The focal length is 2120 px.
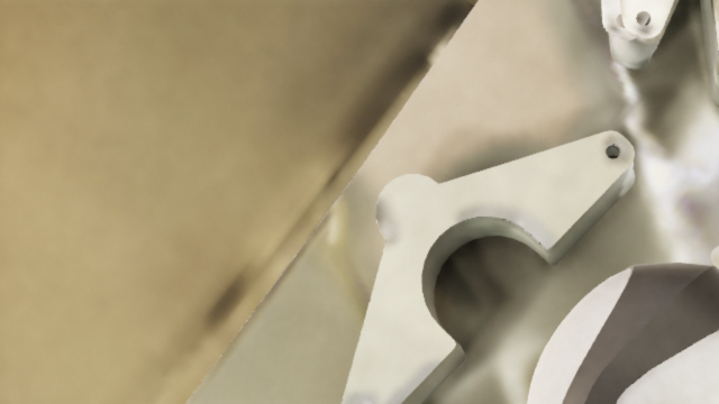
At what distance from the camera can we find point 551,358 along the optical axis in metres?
0.789

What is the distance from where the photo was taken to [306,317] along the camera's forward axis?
113.2 centimetres

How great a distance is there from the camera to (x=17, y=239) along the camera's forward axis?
6.478 feet

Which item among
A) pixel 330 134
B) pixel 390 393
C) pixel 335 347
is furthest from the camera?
pixel 330 134

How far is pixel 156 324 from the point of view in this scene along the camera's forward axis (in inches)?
76.94

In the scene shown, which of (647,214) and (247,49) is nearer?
(647,214)

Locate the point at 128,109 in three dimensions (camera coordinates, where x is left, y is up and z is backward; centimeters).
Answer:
(21.6, 8.7, -197.8)

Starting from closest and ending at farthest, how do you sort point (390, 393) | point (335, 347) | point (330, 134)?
point (390, 393), point (335, 347), point (330, 134)

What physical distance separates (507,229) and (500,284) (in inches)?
1.37

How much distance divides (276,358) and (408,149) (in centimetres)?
13.2

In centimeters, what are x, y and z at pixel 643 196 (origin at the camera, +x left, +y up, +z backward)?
(-15.1, 0.3, -112.3)

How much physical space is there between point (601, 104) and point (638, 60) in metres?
0.044

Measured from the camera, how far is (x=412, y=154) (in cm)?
113.6

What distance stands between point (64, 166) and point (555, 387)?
126.5cm

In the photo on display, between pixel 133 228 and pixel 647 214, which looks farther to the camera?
pixel 133 228

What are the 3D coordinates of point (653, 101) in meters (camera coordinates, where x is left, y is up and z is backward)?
(-0.157, 0.054, -1.128)

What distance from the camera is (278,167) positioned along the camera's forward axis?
1.960 meters

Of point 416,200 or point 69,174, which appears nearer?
point 416,200

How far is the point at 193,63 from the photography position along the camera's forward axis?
197.8cm

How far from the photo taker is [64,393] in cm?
195.5

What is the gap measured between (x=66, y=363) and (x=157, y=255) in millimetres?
130

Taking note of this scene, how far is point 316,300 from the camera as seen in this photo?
3.716 feet

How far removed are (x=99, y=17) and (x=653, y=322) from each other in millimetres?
1295
